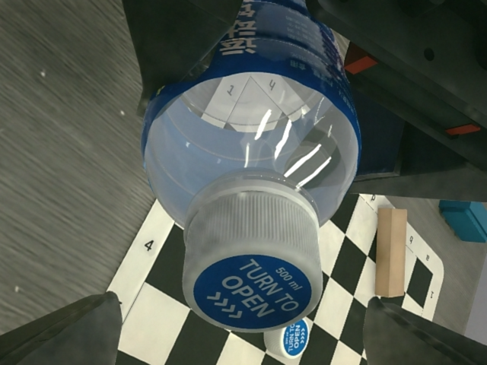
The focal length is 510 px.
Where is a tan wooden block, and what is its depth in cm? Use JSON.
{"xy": [389, 237], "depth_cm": 42.2}
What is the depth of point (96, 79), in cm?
26.1
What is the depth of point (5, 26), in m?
0.231
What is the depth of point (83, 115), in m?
0.256
